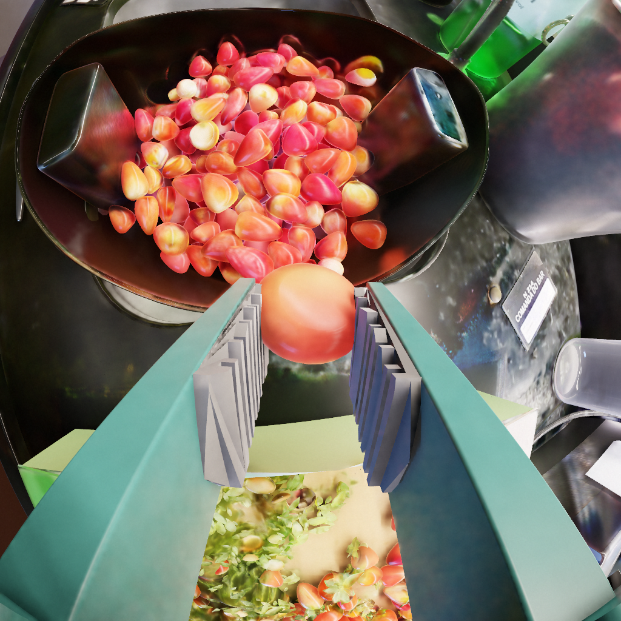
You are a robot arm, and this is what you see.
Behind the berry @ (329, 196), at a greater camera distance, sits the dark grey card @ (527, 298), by 46 millimeters.
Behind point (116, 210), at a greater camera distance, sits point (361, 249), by 99 millimeters.
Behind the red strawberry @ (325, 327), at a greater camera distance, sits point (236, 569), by 99 millimeters.
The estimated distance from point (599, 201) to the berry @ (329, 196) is 206 millimeters.
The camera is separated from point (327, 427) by 184 millimeters.
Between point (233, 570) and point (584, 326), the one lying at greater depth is point (584, 326).
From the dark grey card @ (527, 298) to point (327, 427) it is 239 millimeters.
